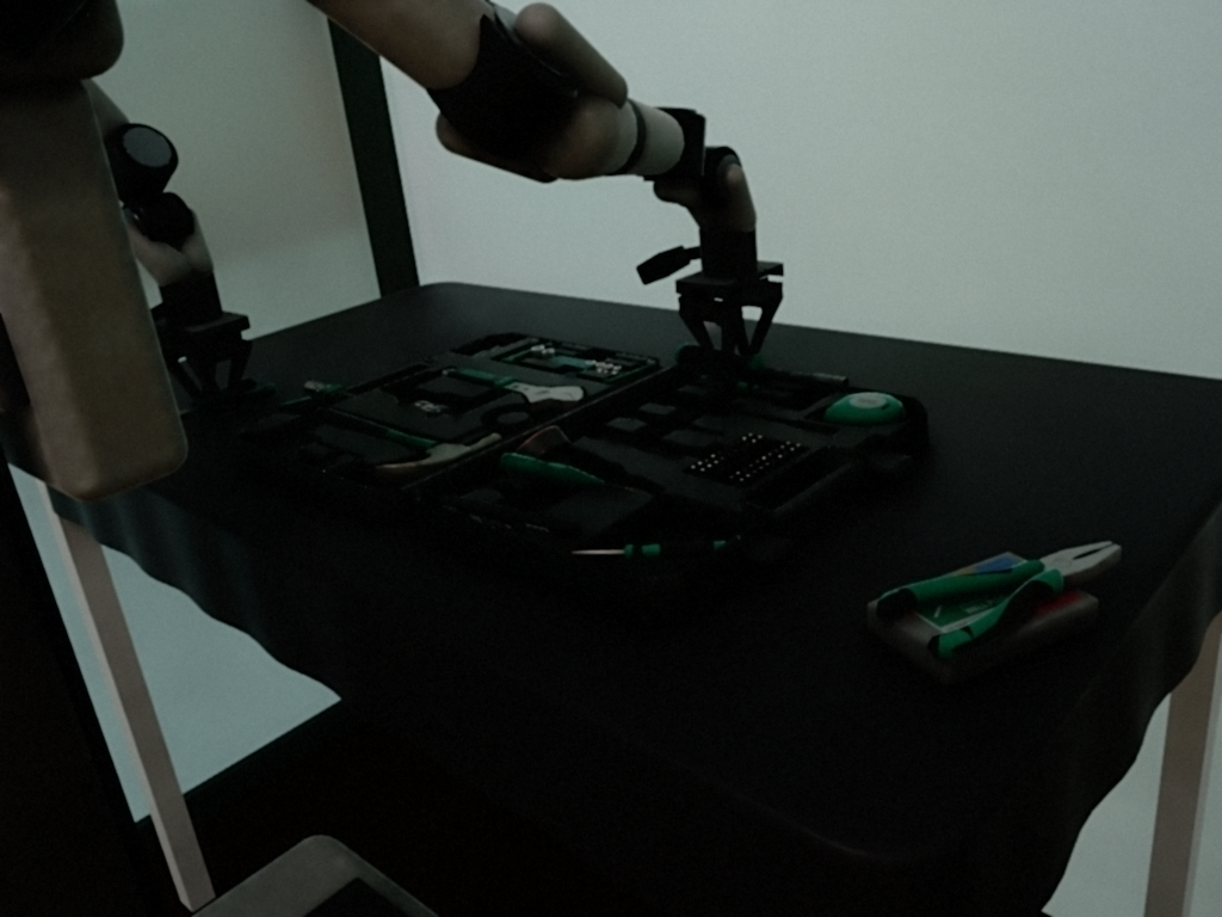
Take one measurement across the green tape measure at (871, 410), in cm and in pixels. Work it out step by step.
Actual span ≈ 6.3 cm
Endpoints: (825, 410), (904, 410)
Span in pixels = 904 − 825 = 79 px
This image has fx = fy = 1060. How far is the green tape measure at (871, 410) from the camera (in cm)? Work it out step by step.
Depth = focal length × actual span / span in pixels = 1060 × 6.3 / 79 = 84.5 cm
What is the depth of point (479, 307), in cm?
147.8
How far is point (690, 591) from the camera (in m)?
0.67
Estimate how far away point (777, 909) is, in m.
0.53
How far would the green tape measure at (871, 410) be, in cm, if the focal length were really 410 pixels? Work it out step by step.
Depth = focal length × actual span / span in pixels = 410 × 6.3 / 79 = 32.7 cm
